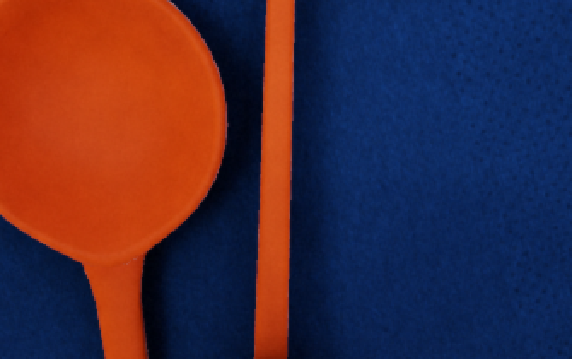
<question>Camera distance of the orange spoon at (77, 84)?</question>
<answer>Approx. 5.7 inches</answer>
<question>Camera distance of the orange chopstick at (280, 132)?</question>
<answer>Approx. 5.3 inches</answer>
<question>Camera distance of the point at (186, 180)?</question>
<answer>Approx. 5.5 inches</answer>
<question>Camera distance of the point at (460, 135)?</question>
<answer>Approx. 5.7 inches</answer>
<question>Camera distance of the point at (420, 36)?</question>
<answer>Approx. 5.5 inches</answer>
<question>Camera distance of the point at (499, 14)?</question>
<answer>Approx. 5.5 inches</answer>
